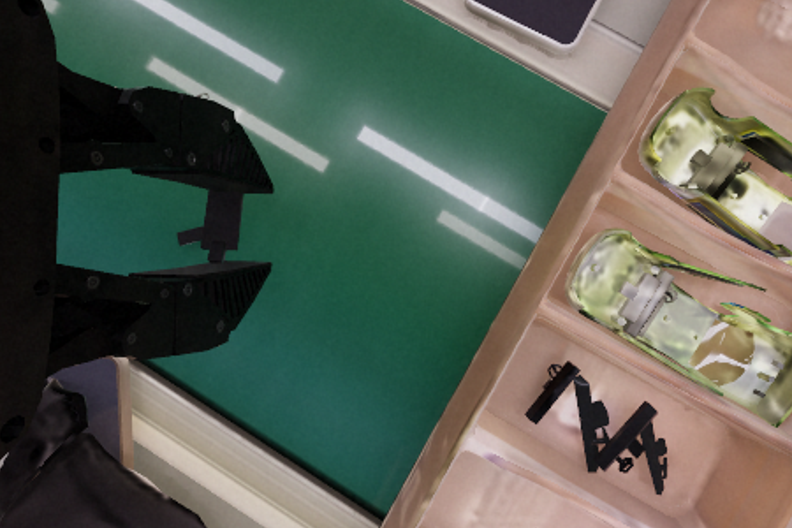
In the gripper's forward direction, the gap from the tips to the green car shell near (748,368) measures 3.6 centimeters.
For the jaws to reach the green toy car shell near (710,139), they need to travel 25.8 centimeters to the right, 5.1 centimeters up and 3.7 centimeters forward.
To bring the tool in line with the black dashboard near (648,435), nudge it right.
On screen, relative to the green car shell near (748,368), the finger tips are higher.
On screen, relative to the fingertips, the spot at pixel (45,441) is lower.
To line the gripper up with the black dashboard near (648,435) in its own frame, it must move 12.1 centimeters down.
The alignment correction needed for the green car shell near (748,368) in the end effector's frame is 27.7 centimeters to the right and 8.0 centimeters down.
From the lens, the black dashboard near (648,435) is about 22.6 centimeters away.
